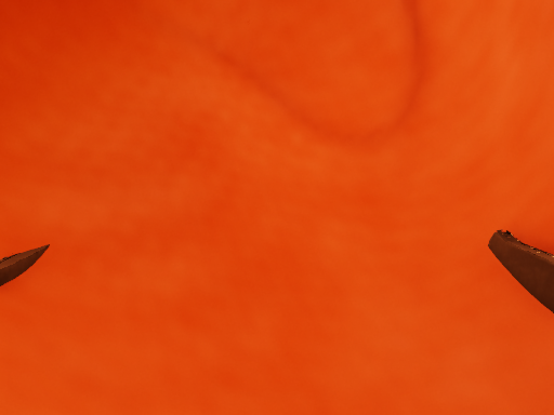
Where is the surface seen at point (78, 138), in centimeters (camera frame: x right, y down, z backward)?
(-4.3, -1.5, -9.7)

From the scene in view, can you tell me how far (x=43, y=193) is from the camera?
0.282ft

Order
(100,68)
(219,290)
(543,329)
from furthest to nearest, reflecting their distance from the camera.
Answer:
(100,68), (219,290), (543,329)

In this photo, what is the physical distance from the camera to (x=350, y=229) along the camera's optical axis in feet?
0.34

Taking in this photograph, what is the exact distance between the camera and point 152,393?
0.06 m

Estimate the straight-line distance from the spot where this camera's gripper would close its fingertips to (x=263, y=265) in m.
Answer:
0.005

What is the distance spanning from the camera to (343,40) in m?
0.11

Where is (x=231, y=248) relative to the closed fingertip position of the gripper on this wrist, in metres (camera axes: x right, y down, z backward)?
(-0.009, -0.002, -0.003)

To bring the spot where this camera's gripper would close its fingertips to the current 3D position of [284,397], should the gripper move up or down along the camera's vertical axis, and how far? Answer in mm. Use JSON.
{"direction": "down", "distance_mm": 19}

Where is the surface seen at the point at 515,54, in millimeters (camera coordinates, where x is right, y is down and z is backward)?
(45, -29, -85)

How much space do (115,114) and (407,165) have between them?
0.07 meters

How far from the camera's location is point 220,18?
0.369 ft

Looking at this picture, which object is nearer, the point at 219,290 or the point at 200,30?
the point at 219,290

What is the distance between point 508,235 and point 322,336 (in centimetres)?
3.7

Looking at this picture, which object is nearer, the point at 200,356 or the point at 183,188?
the point at 200,356

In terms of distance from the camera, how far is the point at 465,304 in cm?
7.9

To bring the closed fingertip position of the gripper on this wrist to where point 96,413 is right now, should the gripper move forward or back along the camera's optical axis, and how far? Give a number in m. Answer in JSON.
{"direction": "back", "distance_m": 0.037}

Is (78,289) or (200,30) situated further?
(200,30)

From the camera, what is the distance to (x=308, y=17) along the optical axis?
113mm

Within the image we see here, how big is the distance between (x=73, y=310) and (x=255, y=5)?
0.273 ft

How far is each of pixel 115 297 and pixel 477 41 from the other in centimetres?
9.0

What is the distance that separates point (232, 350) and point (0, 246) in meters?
0.04

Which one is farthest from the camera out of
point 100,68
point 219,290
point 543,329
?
point 100,68

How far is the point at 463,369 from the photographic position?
0.07 m

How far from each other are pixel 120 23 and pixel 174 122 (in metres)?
0.03

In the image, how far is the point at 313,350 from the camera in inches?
3.11

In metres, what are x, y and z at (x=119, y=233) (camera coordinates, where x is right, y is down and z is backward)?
(-0.030, 0.005, -0.085)
